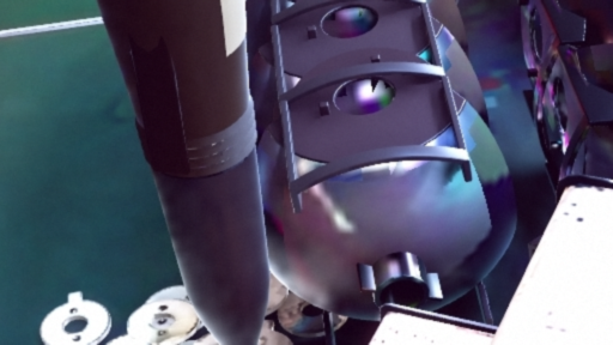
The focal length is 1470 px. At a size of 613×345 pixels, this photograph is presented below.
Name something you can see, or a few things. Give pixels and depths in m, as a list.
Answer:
- washer (168, 336): 0.546 m

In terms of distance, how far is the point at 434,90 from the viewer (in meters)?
0.512

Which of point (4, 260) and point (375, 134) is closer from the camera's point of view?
point (375, 134)

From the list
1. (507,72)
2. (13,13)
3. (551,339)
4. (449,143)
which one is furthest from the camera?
(13,13)

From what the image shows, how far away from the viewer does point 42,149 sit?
663 millimetres

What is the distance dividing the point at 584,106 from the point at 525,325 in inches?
7.02

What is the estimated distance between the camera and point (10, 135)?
0.674 metres

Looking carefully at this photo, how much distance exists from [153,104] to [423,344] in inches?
4.32

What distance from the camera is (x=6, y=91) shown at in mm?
704

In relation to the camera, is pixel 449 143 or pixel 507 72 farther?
pixel 507 72

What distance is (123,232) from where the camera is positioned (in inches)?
23.96

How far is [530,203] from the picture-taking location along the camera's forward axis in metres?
0.594

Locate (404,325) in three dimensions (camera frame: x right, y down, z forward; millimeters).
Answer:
(29, 45, 431)

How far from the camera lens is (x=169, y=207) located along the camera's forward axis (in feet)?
1.335

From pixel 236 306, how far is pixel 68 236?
201 mm

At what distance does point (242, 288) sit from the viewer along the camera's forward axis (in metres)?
0.423

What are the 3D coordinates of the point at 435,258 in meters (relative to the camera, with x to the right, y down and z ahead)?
(0.044, 0.029, 0.498)

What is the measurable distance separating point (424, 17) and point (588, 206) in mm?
189
